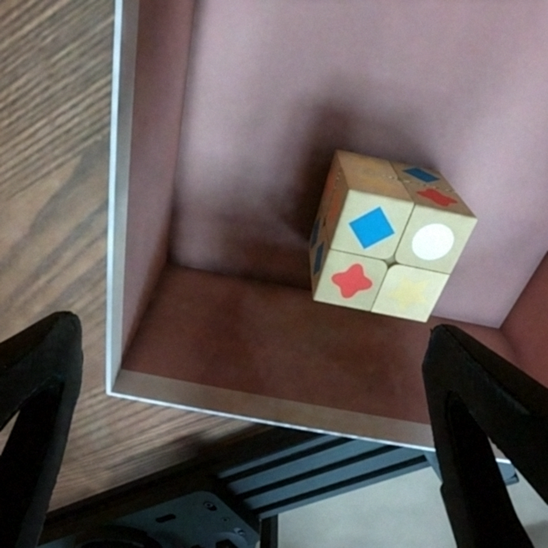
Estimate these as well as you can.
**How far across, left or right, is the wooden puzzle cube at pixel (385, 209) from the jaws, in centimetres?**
Should be 4.4 centimetres to the right.

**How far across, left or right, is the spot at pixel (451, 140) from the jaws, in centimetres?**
Should be 8.1 centimetres to the right.

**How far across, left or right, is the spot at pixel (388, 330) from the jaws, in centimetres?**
Should be 6.1 centimetres to the right.

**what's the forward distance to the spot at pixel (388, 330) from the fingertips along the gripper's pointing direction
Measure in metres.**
About 0.097 metres along the axis.

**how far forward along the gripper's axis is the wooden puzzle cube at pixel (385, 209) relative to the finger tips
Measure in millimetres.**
Roughly 75 millimetres.

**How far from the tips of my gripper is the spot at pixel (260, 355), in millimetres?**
It's 98 millimetres.

